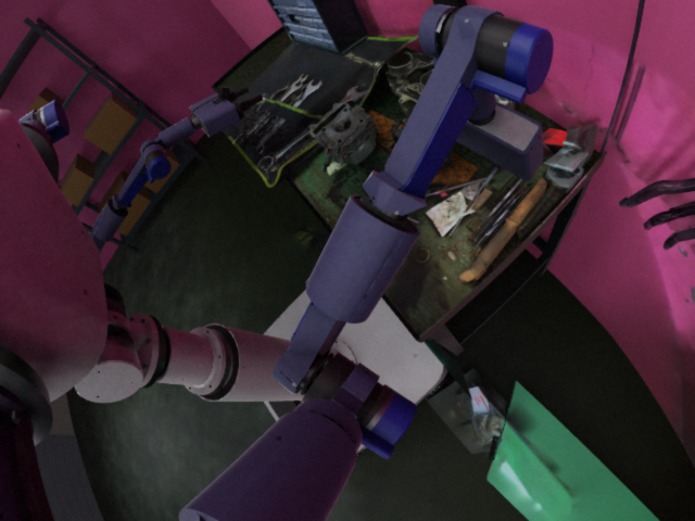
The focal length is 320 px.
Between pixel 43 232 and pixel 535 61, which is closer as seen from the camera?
pixel 535 61

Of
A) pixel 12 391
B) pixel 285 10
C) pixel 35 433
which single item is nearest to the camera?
pixel 12 391

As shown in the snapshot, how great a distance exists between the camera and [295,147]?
72.4cm

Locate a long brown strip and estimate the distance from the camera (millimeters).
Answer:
(525, 221), 471 millimeters

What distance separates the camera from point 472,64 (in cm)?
19.0

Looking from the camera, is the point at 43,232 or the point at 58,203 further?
the point at 58,203

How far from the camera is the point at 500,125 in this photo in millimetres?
312

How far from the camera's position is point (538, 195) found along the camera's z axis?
18.29 inches

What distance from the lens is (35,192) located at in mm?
219

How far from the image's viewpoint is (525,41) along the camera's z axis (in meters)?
0.153

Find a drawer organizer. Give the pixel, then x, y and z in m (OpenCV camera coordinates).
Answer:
(338, 23), at (-0.025, -0.642, 0.702)

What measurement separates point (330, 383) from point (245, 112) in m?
0.890

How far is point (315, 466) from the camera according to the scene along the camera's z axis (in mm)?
172

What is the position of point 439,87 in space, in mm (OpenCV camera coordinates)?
(67, -126, 203)

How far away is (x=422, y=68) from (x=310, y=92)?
1.034ft

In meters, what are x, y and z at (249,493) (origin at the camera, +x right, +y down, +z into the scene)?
(-0.053, 0.125, 0.134)

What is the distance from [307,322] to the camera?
287mm

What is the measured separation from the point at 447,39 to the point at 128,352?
49.9 cm

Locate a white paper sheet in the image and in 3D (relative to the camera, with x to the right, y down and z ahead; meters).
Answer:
(453, 204), at (0.191, -0.101, 0.550)

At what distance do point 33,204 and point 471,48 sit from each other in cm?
41.7

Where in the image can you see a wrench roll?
(318, 64)
